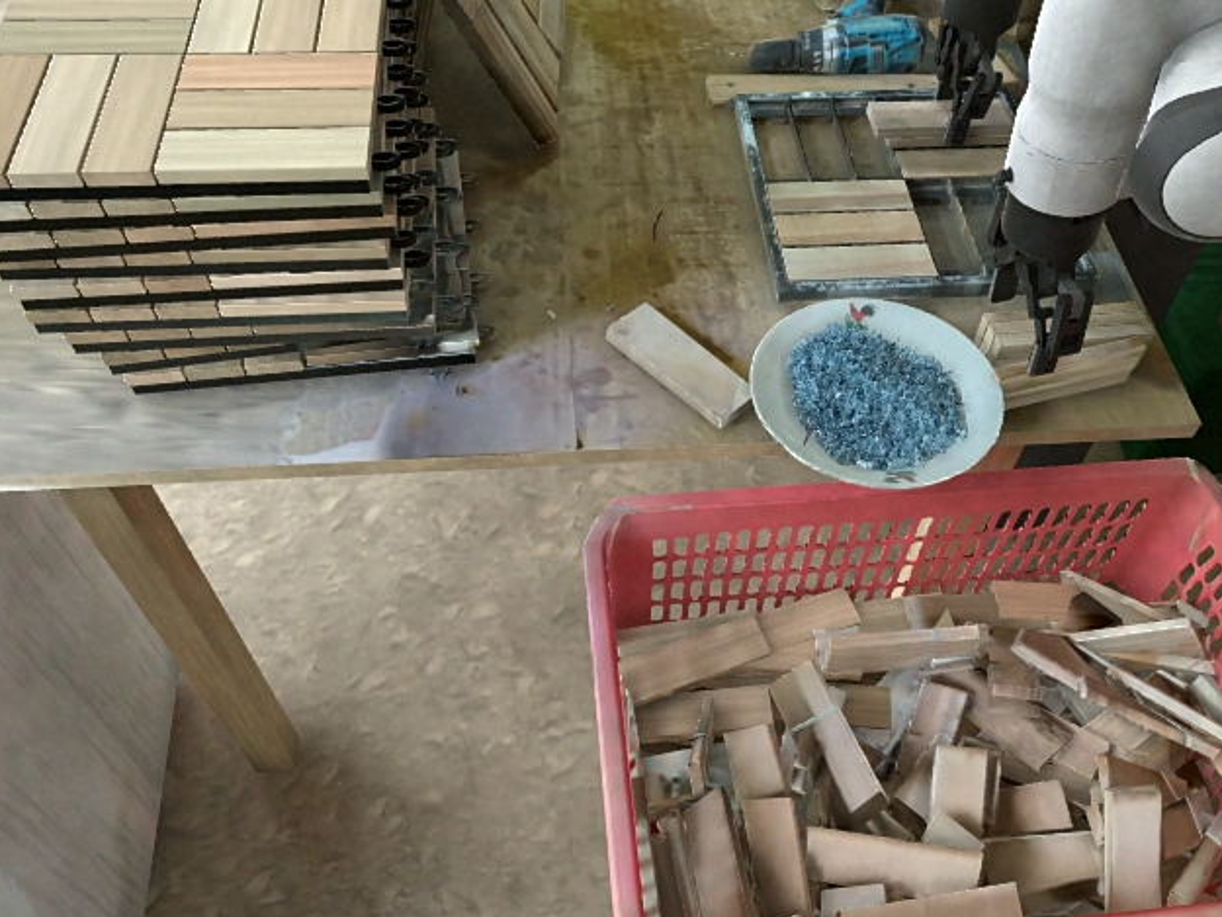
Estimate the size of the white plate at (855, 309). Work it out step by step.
Physical span ≈ 21.7 cm
Edge pixels: (751, 393), (1002, 393)
Apparent span = 1002 - 751 = 251 px
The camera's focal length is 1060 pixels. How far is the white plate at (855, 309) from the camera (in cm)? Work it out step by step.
Distance = focal length × physical span / apparent span = 1060 × 21.7 / 251 = 91.6 cm
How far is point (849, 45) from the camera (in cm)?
118.9
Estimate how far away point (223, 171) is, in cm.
74.5
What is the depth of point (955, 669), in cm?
104.0
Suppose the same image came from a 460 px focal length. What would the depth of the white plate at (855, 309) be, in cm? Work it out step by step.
Distance = focal length × physical span / apparent span = 460 × 21.7 / 251 = 39.8 cm
